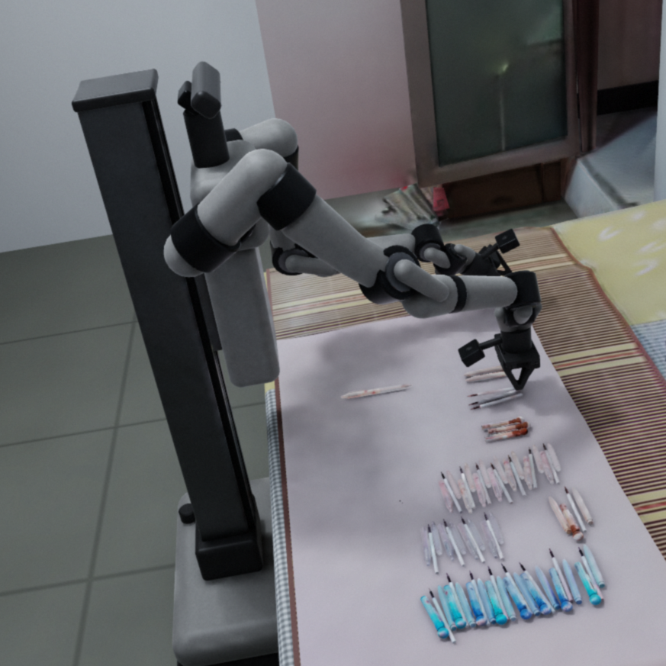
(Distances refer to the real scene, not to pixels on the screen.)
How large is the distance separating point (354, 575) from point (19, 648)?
1.008 meters

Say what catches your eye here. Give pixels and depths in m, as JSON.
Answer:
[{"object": "glass cabinet", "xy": [536, 8], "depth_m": 3.200}]

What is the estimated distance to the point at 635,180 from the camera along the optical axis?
327.4 centimetres

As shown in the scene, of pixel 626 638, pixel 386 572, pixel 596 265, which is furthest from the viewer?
pixel 596 265

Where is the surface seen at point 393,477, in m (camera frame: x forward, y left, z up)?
(1.696, -0.109, -0.263)

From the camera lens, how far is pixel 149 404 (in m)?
2.843

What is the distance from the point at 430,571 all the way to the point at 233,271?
0.588 meters

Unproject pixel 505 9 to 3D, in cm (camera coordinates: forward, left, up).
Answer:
(319.3, -59.3, 111.3)

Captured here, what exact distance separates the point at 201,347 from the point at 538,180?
223.1 centimetres

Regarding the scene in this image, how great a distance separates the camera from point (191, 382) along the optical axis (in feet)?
5.627

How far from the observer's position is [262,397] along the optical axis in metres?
2.797

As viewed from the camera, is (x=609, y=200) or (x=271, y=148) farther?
(x=609, y=200)

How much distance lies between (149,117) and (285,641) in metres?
0.837

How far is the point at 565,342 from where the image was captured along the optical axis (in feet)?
6.413

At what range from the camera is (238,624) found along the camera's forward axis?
184.4 centimetres

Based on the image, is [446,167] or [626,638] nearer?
[626,638]

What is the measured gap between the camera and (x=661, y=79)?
266.7 centimetres

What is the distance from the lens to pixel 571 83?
3346mm
